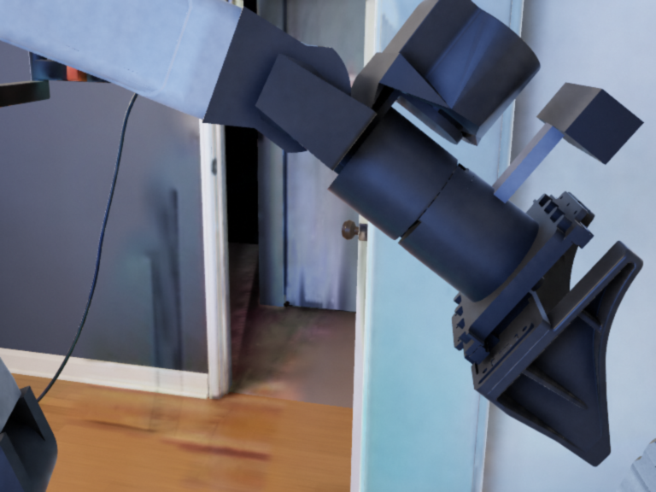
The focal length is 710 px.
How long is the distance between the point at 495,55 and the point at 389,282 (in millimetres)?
374

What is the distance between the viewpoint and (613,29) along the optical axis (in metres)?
0.636

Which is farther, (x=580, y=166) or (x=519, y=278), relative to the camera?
(x=580, y=166)

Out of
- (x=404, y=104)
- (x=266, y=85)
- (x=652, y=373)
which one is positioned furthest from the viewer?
(x=652, y=373)

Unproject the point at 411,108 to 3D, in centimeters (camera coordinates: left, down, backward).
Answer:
(-4.6, -7.5, -38.8)

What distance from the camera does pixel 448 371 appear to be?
0.710 m

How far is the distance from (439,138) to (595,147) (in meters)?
0.330

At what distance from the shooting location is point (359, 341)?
192.6cm

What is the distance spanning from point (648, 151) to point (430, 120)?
0.372m

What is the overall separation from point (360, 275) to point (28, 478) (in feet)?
4.978

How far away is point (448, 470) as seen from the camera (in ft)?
2.421

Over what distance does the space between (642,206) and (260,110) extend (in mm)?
472

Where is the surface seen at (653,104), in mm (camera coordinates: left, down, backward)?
(-297, -129, -644)

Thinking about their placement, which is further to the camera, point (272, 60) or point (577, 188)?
point (577, 188)

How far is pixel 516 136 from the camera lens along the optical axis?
678mm

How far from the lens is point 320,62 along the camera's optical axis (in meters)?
0.338

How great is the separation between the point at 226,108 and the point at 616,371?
545 millimetres

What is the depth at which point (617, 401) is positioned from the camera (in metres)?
0.723

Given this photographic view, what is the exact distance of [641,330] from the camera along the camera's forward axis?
0.699m

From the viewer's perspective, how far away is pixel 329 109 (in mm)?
338

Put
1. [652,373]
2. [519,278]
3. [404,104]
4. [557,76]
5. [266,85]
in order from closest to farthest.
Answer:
[266,85]
[519,278]
[404,104]
[557,76]
[652,373]

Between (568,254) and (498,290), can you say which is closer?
(498,290)

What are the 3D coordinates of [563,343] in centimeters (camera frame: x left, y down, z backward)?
(-11.9, 4.9, -35.7)
